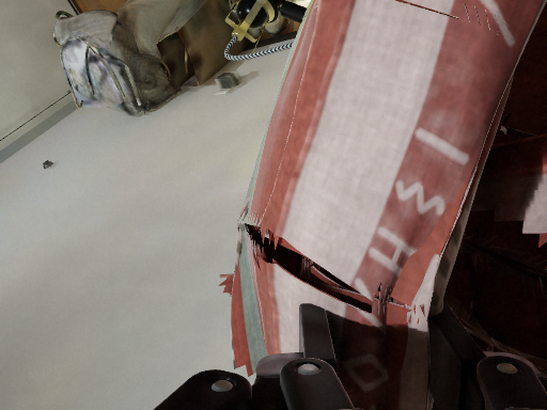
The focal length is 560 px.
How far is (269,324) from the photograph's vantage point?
18.8cm

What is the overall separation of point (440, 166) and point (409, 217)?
1.5 centimetres

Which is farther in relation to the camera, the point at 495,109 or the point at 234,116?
the point at 234,116

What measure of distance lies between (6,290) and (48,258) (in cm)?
13.4

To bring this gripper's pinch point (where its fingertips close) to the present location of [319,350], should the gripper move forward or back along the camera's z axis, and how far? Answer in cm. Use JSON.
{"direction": "back", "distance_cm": 3.4}

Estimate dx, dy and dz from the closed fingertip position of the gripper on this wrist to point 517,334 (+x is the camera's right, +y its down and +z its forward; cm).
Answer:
(5.6, 0.7, 2.9)

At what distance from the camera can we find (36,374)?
3.586 feet

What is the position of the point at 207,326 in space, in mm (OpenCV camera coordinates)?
(-111, 205, 953)

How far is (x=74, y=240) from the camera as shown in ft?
5.225

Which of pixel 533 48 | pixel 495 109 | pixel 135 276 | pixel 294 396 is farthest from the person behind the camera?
pixel 135 276

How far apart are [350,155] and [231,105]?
181.9 centimetres

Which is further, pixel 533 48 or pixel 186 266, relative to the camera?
pixel 186 266

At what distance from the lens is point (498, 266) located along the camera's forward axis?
8.48 inches

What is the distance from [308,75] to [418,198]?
0.165 ft

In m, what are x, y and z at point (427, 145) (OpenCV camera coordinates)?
(0.040, -0.015, 0.145)

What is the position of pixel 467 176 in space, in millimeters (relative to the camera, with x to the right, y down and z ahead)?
(49, -7, 143)

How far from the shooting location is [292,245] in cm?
16.9

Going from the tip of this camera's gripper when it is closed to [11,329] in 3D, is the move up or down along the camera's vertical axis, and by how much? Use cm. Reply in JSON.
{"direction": "down", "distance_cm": 25.2}

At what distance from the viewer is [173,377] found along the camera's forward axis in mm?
886

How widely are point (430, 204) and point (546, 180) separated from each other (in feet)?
0.162

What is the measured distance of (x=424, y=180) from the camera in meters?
0.145

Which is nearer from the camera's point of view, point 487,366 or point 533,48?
point 487,366

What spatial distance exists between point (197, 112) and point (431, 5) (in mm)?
1969

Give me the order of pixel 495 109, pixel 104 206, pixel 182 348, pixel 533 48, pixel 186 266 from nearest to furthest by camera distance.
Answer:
pixel 495 109 < pixel 533 48 < pixel 182 348 < pixel 186 266 < pixel 104 206

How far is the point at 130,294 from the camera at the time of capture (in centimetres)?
117.6

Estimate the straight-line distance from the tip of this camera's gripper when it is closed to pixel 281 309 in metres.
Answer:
0.029

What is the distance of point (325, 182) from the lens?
0.162 meters
